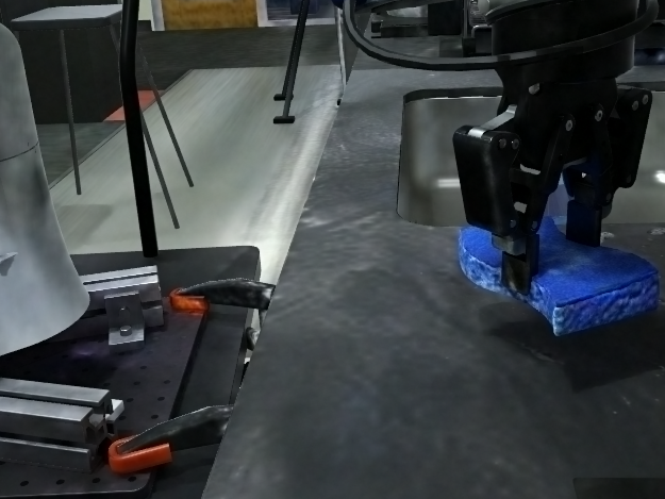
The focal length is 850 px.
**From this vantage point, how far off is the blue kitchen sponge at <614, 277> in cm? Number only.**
47

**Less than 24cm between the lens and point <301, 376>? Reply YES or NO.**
NO

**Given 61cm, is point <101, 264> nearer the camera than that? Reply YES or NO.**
NO

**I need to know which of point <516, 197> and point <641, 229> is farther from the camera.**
point <641, 229>

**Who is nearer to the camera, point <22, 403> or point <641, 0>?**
point <22, 403>

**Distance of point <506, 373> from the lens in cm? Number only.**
50

